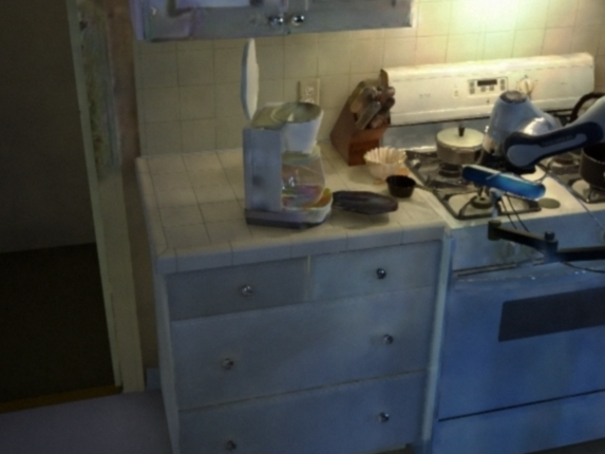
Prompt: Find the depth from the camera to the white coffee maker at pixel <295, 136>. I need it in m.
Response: roughly 2.08 m

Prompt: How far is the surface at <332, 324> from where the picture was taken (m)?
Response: roughly 2.30 m

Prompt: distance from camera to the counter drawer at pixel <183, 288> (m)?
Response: roughly 2.11 m

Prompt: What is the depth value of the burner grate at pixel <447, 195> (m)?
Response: roughly 2.34 m

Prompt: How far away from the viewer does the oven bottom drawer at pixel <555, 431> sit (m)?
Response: roughly 2.68 m

